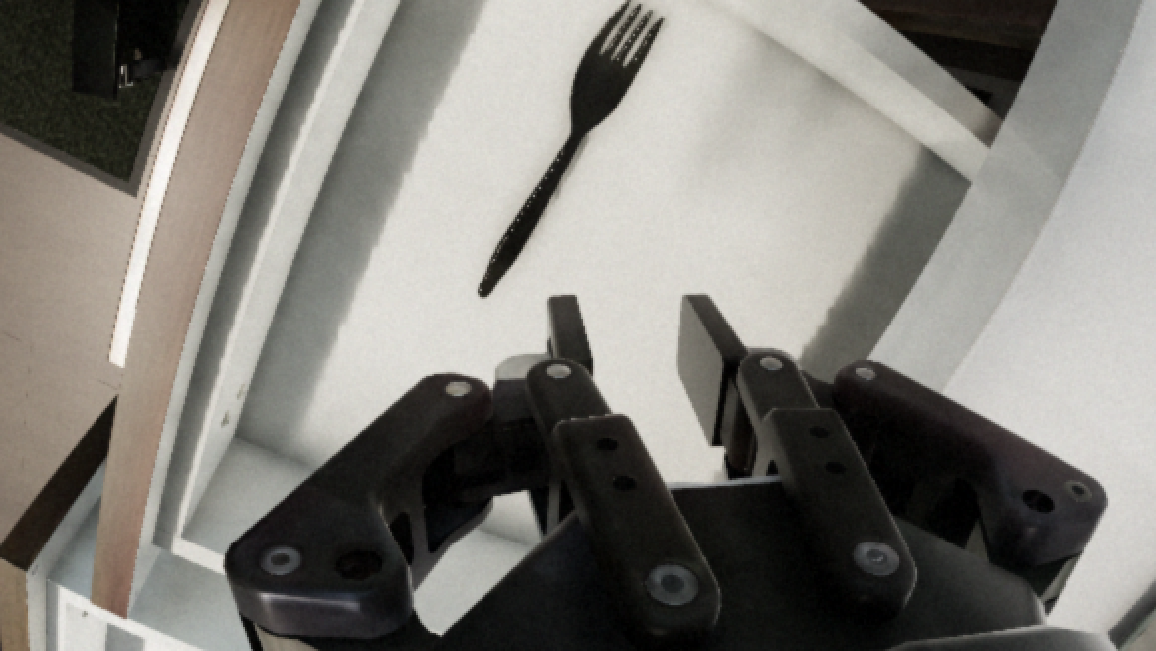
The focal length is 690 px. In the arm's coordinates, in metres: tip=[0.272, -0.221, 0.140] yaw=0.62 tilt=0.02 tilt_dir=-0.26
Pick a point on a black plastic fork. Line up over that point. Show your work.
Black plastic fork: at (609, 88)
Where the gripper would land: (559, 187)
Offset right in the picture ~ 0.021 m
Offset up in the picture ~ 0.044 m
Picture right, in the arm's axes = (cos(yaw), sin(yaw)) = (cos(0.62), sin(0.62)) = (0.814, 0.581)
Picture up, in the arm's axes = (-sin(yaw), cos(yaw)) = (-0.581, 0.814)
Move = offset right * picture right + offset up * picture up = 0.021 * (0.814, 0.581) + 0.044 * (-0.581, 0.814) = (-0.008, 0.048) m
New position = tip + move = (0.272, -0.221) + (-0.008, 0.048) = (0.264, -0.173) m
Length of the move = sqrt((-0.008)**2 + 0.048**2) = 0.049 m
Lined up before the move (within 0.02 m)? 0.049 >= 0.02, so no
